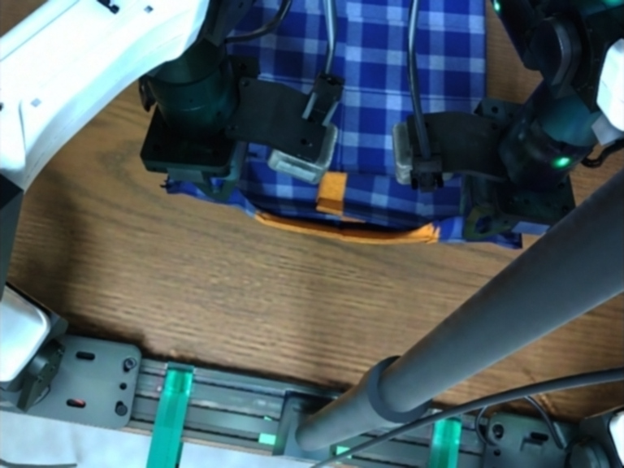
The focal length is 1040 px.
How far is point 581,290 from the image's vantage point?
228 millimetres

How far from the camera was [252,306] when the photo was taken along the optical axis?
3.039 feet

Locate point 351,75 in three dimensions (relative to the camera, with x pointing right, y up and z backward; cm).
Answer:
(3.7, 14.9, -98.0)

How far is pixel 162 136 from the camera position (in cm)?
73.2

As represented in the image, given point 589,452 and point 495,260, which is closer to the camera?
point 589,452

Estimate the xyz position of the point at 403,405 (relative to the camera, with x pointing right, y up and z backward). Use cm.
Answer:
(3.8, -7.1, -43.4)

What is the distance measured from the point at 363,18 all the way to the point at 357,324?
295 millimetres

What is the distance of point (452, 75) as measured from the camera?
3.250ft

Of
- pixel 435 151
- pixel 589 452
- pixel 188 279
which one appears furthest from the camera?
pixel 188 279

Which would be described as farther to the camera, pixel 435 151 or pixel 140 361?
pixel 140 361

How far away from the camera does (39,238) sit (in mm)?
922

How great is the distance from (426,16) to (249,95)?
0.326 metres

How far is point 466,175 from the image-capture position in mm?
789

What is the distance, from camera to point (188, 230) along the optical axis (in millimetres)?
936

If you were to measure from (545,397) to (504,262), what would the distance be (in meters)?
0.127

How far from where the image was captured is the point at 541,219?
2.418 feet

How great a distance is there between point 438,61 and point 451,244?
0.583 ft

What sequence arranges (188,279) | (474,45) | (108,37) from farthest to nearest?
(474,45)
(188,279)
(108,37)

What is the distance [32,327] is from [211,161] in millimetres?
165

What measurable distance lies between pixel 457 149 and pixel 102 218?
0.352 meters

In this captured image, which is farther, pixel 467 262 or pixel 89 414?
pixel 467 262

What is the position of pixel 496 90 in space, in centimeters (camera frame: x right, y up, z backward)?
(17.7, 13.8, -99.7)

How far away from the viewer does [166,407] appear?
0.865m
